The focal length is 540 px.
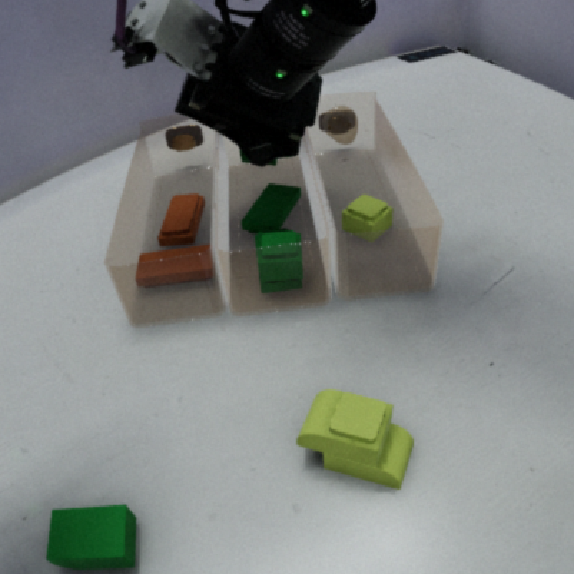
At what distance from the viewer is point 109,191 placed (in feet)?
1.870

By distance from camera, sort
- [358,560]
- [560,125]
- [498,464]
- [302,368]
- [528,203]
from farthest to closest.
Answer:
[560,125]
[528,203]
[302,368]
[498,464]
[358,560]

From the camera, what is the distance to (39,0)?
0.500 meters

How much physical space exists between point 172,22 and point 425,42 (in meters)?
0.636

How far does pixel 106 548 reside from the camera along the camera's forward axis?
257 mm

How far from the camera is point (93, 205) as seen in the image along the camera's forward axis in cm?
55.2

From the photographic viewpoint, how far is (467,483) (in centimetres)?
29.3

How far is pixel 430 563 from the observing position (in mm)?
260

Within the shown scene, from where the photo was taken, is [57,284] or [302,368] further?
[57,284]

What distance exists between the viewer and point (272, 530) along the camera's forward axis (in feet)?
0.929

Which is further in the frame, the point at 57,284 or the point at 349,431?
the point at 57,284

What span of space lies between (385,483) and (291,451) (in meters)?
0.062

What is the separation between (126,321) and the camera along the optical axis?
417mm

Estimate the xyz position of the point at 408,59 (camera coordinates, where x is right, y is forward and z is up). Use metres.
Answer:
(0.188, 0.796, 0.363)

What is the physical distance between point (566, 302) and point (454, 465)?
180mm

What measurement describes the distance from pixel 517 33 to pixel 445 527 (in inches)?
31.76

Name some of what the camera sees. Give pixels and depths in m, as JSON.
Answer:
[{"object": "yellow green toy brick", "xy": [338, 422], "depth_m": 0.284}, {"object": "brown toy brick", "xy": [181, 208], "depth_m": 0.493}]

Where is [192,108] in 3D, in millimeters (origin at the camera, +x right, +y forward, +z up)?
(-67, 378, 131)
